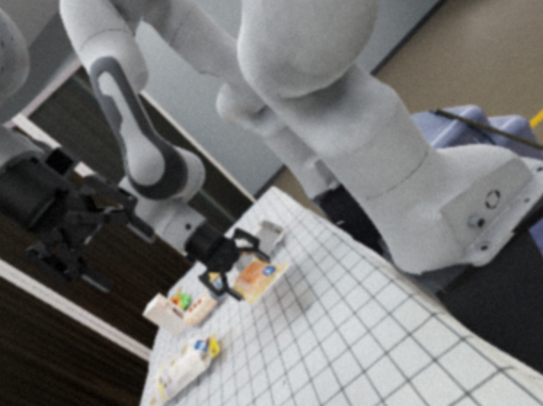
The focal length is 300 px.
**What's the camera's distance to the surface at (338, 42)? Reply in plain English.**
The camera is 25.4 cm from the surface at (338, 42).

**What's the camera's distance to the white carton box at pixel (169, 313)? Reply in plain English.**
The camera is 88.0 cm from the white carton box at pixel (169, 313).

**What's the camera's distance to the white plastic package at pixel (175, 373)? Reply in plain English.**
The camera is 62.3 cm from the white plastic package at pixel (175, 373).

